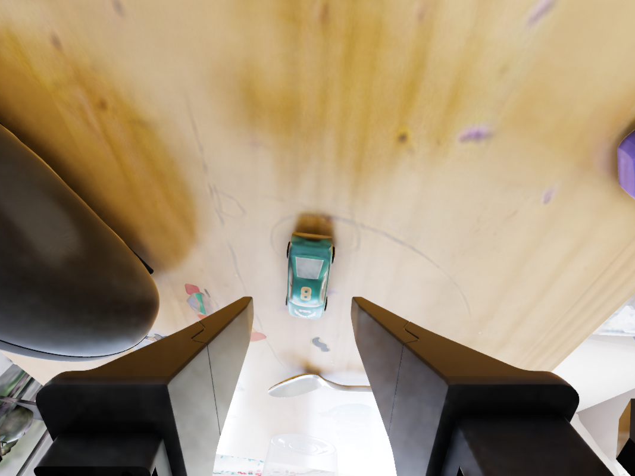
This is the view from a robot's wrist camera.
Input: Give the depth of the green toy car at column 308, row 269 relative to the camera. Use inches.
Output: 6.4 inches
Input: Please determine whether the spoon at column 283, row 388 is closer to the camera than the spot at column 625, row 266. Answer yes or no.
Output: No
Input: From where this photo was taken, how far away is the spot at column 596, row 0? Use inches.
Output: 4.0 inches
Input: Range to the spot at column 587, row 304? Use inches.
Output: 7.4 inches
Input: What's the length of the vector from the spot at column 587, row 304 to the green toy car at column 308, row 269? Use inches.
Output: 6.3 inches
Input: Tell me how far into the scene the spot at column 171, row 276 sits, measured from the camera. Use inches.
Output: 8.1 inches
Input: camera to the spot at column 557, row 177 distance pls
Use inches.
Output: 5.5 inches
